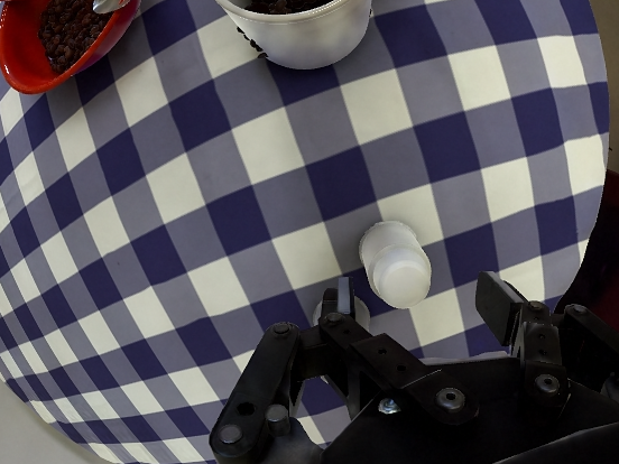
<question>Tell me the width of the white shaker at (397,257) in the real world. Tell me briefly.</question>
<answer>About 3.7 cm, judging by the image.</answer>
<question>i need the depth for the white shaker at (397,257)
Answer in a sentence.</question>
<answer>I'd say 18.5 cm.</answer>
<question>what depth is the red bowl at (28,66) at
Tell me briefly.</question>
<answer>Around 16.4 cm.</answer>
